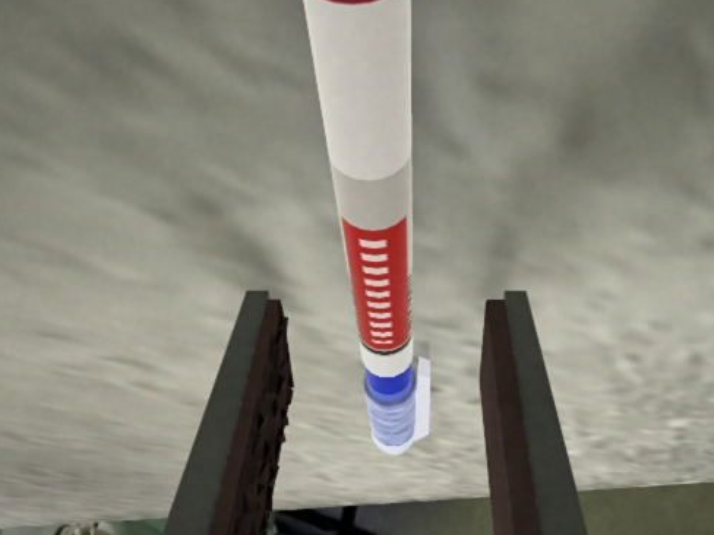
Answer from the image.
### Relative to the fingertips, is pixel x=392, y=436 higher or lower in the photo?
Lower

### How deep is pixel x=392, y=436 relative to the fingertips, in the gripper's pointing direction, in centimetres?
1.9 cm

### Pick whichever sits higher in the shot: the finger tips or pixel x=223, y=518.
The finger tips

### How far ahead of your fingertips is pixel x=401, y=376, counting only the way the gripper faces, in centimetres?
0.9 cm

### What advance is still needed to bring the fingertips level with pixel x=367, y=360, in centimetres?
0.6 cm

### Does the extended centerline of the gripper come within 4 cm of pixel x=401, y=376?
Yes

